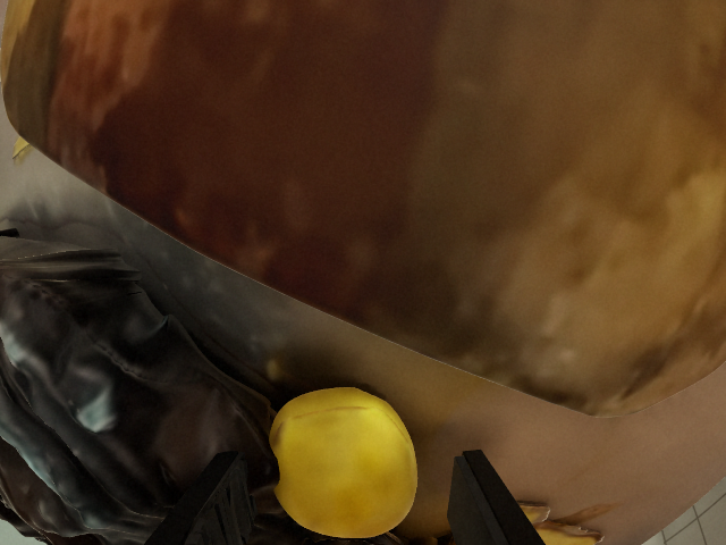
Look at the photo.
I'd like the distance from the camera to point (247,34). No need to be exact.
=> approximately 0.06m
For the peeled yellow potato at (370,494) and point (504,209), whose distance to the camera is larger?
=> the peeled yellow potato at (370,494)
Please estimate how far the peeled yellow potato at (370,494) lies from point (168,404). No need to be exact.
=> approximately 0.07m
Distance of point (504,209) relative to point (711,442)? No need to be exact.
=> approximately 0.19m
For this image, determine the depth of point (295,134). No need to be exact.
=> approximately 0.07m
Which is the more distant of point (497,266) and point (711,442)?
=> point (711,442)
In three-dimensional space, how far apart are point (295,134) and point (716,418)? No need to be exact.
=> approximately 0.22m
